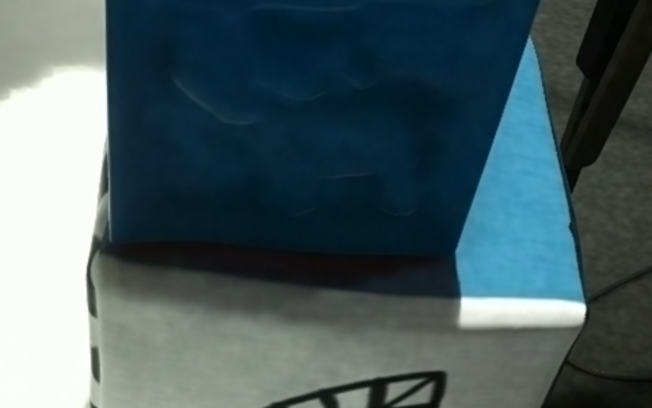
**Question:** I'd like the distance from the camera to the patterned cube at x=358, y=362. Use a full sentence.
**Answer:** Measured from the camera, the patterned cube at x=358, y=362 is 7.1 in away.

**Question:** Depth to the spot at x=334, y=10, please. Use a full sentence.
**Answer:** The camera is separated from the spot at x=334, y=10 by 5.9 in.

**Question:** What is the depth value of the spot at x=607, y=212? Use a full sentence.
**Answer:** The range from the camera to the spot at x=607, y=212 is 52.8 in.

